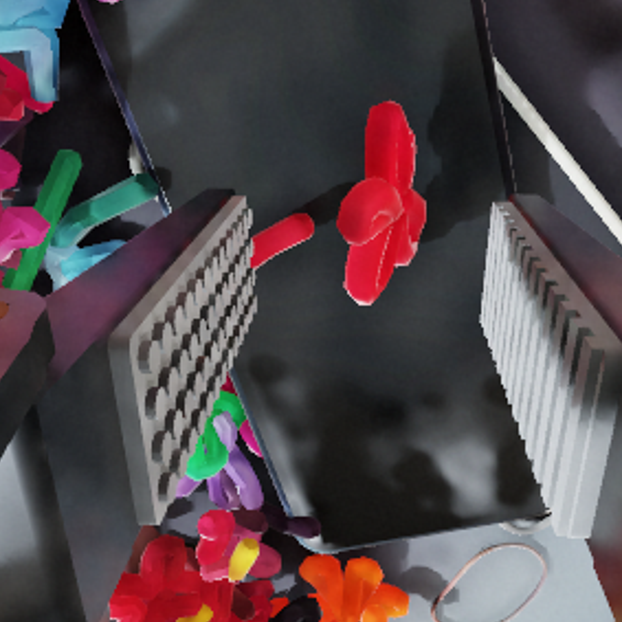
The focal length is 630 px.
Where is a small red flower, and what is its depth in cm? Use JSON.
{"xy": [376, 209], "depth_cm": 11.0}
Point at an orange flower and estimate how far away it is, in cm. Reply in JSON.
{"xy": [361, 594], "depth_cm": 21.0}
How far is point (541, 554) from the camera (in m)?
0.214
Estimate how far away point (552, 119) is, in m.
0.155
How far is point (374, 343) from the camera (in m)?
0.160
